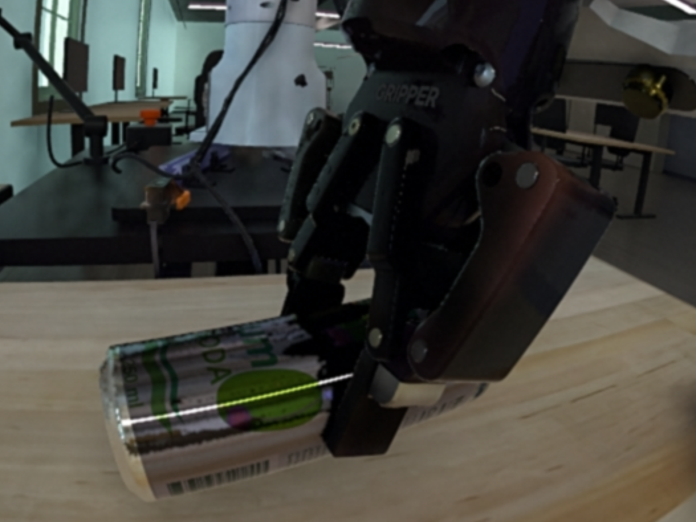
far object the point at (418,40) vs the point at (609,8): The point at (609,8)
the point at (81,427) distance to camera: 17.9 cm
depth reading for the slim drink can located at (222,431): 12.4 cm
